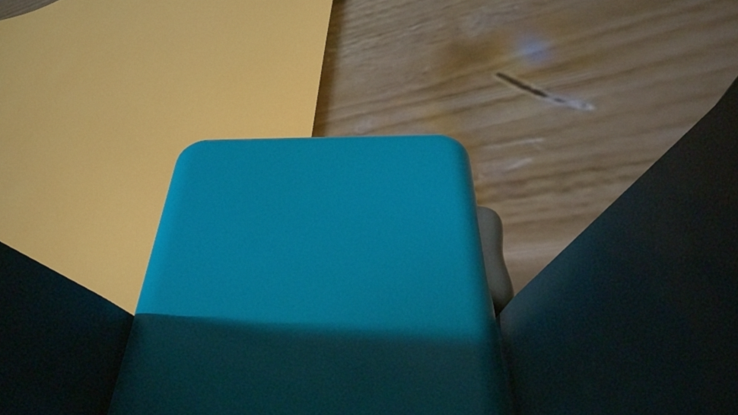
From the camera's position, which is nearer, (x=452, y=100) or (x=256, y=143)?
(x=256, y=143)

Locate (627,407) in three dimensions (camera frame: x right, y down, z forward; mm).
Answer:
(20, 16, 54)

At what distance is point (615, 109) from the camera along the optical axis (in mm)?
205

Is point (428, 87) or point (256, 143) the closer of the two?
point (256, 143)

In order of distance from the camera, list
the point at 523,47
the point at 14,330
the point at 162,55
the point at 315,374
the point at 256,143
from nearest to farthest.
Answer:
the point at 14,330 < the point at 315,374 < the point at 256,143 < the point at 523,47 < the point at 162,55

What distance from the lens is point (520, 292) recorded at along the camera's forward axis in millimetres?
85

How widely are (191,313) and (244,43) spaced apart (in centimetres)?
23.1

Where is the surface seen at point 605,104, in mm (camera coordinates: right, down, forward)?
(71, -31, 208)

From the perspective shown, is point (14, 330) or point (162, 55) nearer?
point (14, 330)

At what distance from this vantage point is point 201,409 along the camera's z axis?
0.088 meters

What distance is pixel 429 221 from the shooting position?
0.353 ft

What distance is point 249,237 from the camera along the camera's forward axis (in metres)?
0.106

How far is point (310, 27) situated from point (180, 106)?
0.224 ft

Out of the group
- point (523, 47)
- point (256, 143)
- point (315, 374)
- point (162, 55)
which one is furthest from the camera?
point (162, 55)

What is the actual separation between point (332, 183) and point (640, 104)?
126 millimetres

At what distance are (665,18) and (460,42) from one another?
6.9 centimetres

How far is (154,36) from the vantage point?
349 millimetres

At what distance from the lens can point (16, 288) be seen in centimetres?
6.9

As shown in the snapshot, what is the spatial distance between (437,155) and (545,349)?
0.049 meters

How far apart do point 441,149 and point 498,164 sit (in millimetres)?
100

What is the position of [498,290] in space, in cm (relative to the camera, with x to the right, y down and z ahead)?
(1.9, 1.2, 10.1)

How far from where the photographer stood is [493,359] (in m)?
0.092

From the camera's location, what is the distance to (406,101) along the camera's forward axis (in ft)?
0.810
